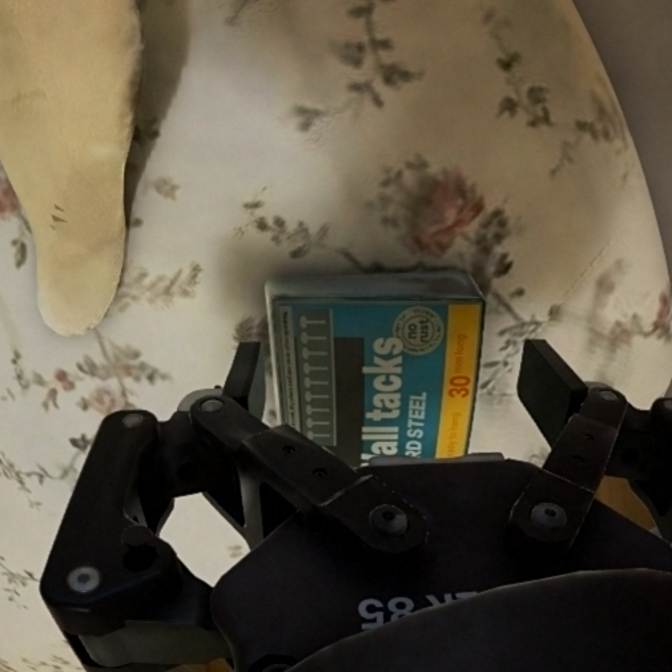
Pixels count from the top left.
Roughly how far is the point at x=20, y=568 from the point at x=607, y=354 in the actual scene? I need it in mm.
Somewhere around 381 millimeters.
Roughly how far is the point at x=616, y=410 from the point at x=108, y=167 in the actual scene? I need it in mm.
Somewhere around 172 millimeters.
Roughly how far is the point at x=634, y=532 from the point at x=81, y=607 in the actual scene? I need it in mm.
Somewhere around 95 millimeters.
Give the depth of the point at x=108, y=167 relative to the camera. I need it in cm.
I'd say 15.5 centimeters.
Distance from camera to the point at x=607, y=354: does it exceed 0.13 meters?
Yes
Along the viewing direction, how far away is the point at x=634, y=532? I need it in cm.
The camera is 7.7 centimeters from the point at x=634, y=532.
